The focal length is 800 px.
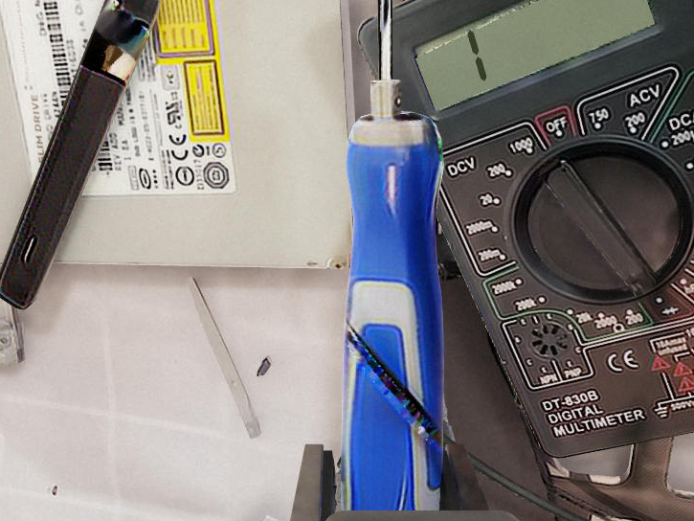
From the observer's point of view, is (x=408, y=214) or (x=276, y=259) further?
(x=276, y=259)

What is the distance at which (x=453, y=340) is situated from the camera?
9.14 inches

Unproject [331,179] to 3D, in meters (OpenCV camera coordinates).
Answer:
(-0.004, -0.022, 0.222)

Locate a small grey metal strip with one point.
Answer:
[249,415]

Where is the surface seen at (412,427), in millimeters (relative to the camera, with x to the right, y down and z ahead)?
(13, 32, 156)

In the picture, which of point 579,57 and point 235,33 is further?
point 235,33

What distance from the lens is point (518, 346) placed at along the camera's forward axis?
0.20 meters

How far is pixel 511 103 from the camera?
7.02 inches

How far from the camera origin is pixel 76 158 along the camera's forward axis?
9.03 inches

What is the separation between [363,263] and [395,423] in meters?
0.03

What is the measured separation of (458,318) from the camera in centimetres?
23.0

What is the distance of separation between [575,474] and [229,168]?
0.445 feet

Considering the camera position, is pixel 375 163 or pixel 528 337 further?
pixel 528 337

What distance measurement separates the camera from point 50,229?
0.24 metres

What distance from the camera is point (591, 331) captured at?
195 millimetres

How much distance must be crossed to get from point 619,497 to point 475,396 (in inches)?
1.99

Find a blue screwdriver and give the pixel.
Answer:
(384, 370)

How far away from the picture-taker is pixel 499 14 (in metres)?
0.17

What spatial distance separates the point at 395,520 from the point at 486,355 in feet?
0.48
